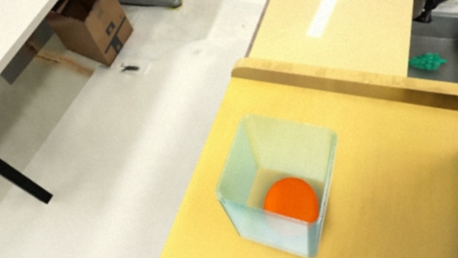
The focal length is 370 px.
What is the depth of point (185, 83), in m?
1.709
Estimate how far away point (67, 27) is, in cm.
180.9
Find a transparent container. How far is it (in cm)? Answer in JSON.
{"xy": [245, 175], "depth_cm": 25.8}
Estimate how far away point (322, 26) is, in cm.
39.8
